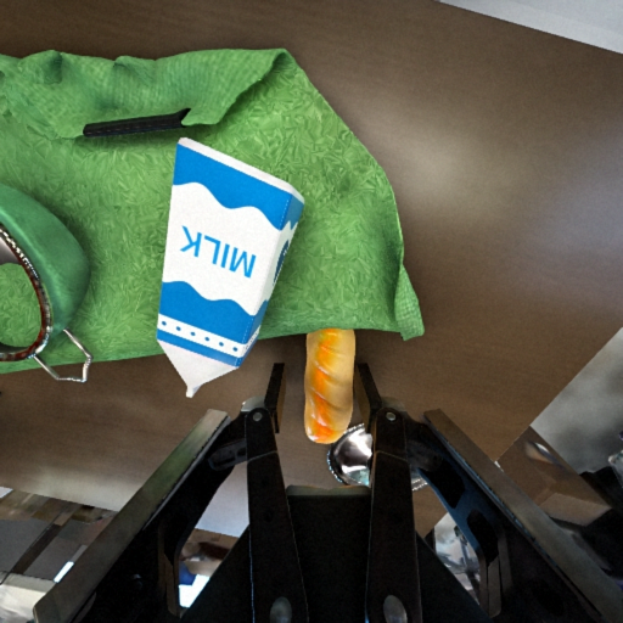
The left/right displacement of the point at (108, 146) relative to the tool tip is 10.5 centimeters left.
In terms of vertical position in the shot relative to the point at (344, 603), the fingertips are further up.
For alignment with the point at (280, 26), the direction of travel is left.
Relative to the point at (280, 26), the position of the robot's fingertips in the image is lower.
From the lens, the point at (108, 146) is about 10.0 centimeters away.
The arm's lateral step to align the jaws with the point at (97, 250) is 12.7 centimeters left.
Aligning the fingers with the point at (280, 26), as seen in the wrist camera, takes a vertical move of 16.7 centimeters up.
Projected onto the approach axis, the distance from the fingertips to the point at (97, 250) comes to 0.5 centimeters.
